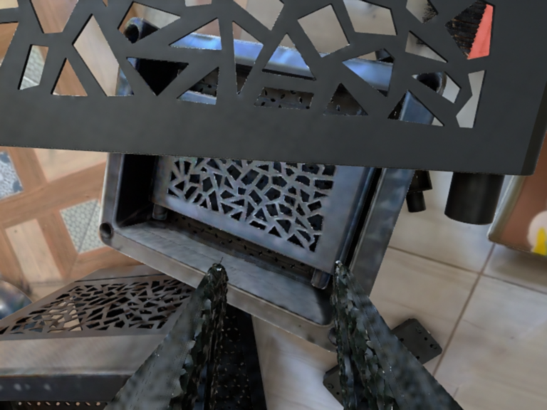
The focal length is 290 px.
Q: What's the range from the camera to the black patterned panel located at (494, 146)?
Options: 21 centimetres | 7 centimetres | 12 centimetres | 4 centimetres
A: 12 centimetres
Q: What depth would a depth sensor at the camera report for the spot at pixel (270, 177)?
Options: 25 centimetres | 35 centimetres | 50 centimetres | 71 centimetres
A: 35 centimetres
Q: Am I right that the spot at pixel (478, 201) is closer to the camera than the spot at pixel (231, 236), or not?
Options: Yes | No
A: Yes
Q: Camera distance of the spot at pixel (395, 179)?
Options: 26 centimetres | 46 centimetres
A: 26 centimetres
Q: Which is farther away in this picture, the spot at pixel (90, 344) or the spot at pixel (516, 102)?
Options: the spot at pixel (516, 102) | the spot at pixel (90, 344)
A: the spot at pixel (90, 344)
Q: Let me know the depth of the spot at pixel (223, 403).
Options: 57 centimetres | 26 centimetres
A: 57 centimetres
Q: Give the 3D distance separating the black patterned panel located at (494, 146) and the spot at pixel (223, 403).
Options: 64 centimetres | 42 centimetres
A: 64 centimetres
